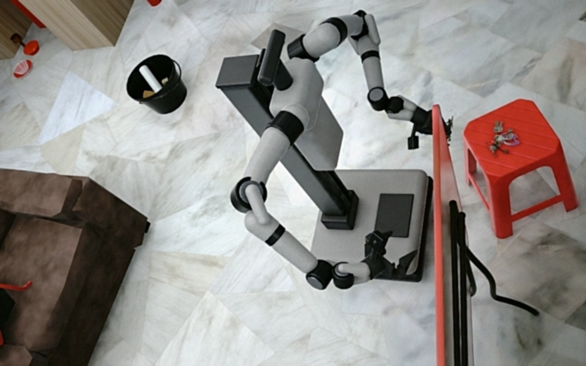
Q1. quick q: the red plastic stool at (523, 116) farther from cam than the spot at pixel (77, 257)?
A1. No.

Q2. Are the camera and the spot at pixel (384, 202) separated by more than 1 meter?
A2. Yes.

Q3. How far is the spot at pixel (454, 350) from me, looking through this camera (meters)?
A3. 1.43 meters.

